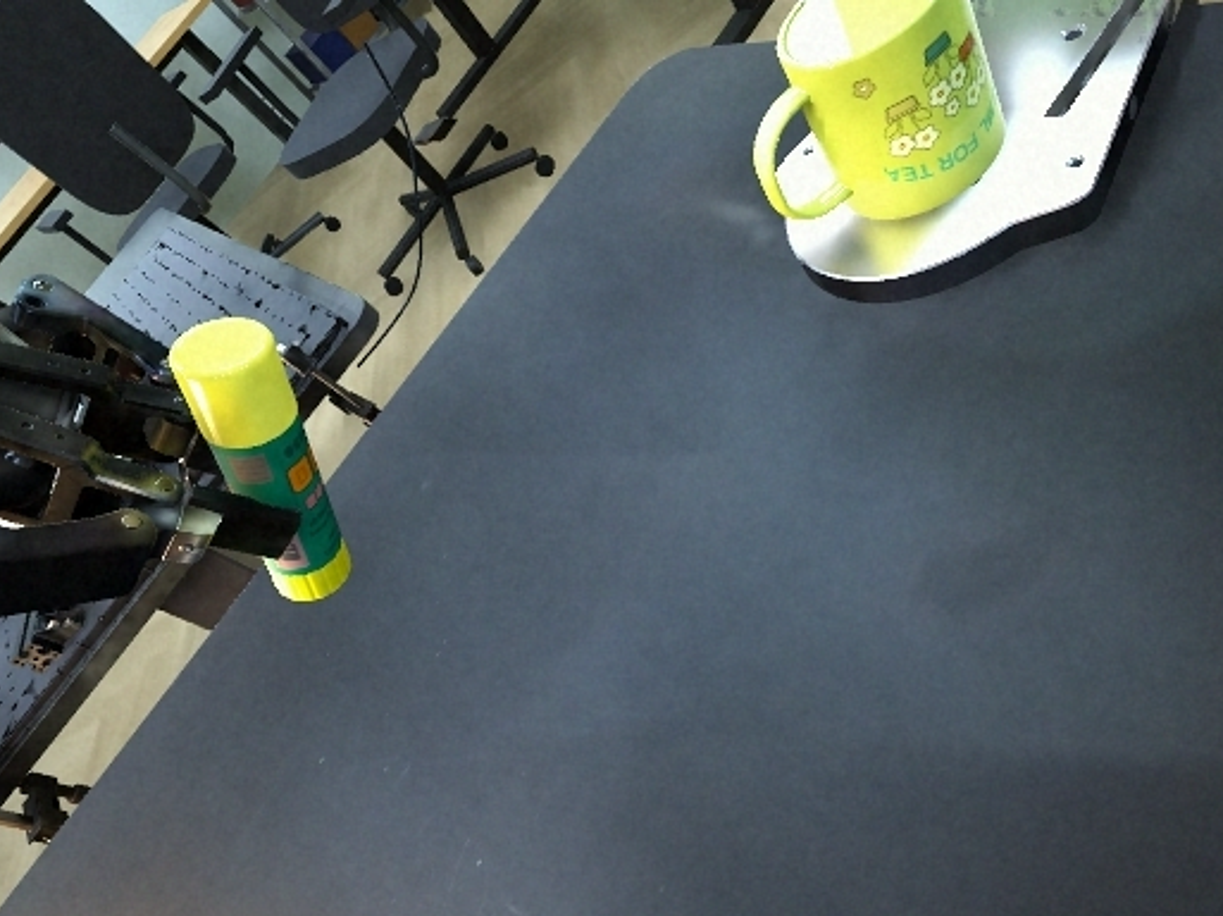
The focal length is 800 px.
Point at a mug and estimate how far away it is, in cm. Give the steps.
Position in the image: (878, 103)
Edge pixels: (768, 110), (1001, 110)
Apparent span = 1001 - 768 = 233 px
Real span ≈ 11.5 cm
Distance from the camera = focal length × real span / apparent span = 800 × 11.5 / 233 = 39.5 cm
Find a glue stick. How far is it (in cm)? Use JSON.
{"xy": [294, 480], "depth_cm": 27.4}
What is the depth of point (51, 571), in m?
0.219
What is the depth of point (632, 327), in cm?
53.5
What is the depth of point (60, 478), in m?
0.238
